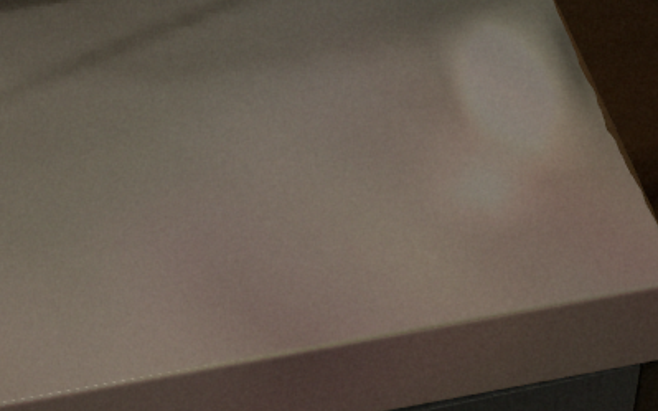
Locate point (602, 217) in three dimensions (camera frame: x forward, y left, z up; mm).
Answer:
(699, -79, -3)

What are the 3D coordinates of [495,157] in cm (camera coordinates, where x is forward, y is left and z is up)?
(71.6, -4.9, 1.4)

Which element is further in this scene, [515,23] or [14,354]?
[515,23]

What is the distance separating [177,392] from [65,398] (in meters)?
0.031

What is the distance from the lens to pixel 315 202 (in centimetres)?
70.4

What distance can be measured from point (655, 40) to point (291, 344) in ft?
4.038

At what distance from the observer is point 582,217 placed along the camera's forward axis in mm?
699

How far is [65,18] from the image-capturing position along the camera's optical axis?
0.760 m

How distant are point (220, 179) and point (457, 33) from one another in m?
0.095

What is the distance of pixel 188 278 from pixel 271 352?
0.036 metres

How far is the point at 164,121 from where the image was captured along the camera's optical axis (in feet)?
2.388

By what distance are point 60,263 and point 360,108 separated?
106 mm

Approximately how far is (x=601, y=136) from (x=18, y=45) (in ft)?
0.592

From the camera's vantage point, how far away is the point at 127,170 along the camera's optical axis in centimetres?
71.3

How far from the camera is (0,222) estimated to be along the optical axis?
69.9 cm

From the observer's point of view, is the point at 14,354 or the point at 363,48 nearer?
the point at 14,354

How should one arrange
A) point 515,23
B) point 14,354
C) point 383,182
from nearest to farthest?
point 14,354, point 383,182, point 515,23

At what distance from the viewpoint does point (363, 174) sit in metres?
0.712

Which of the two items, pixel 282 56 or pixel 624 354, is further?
pixel 282 56

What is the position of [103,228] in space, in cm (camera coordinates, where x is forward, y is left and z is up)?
(69.7, 6.4, -0.7)

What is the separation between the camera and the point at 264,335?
2.193 ft

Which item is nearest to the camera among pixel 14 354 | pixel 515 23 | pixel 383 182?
pixel 14 354

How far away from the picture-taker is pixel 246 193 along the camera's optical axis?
2.318 ft
